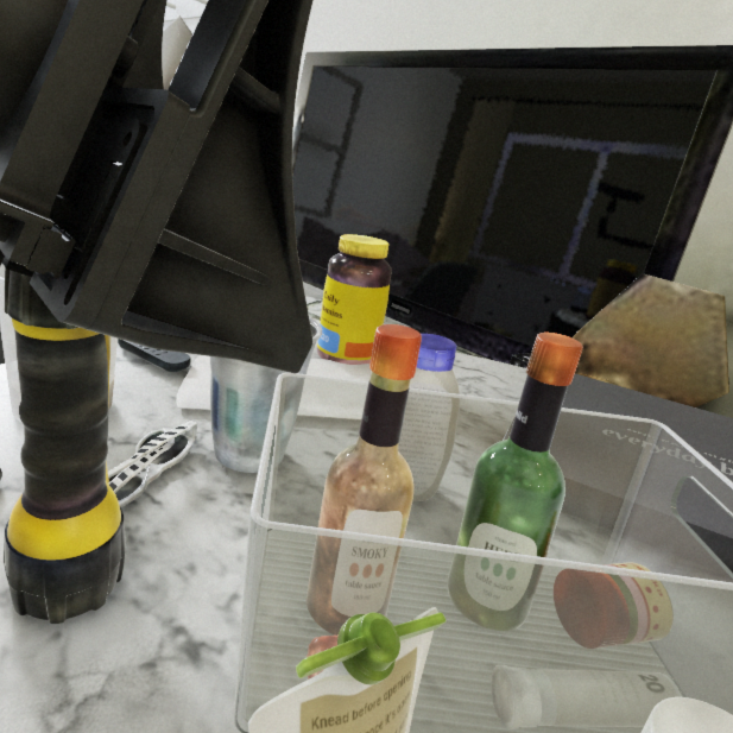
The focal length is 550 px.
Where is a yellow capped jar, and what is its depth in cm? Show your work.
Pixel: (352, 291)
Edge pixels: (345, 364), (361, 256)
Size in pixels = √((361 − 345)² + (364 − 256)²) = 109 px
Real size ≈ 13.6 cm
Distance = focal length × real size ÷ size in pixels = 550 × 13.6 ÷ 109 = 68.6 cm
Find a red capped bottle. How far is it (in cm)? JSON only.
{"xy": [358, 504], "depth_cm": 28.9}
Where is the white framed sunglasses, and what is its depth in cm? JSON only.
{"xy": [127, 485], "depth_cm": 42.8}
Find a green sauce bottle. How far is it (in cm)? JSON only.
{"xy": [515, 511], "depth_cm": 30.7}
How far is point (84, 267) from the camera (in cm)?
11.3
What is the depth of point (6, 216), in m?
0.110
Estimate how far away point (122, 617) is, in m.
0.320
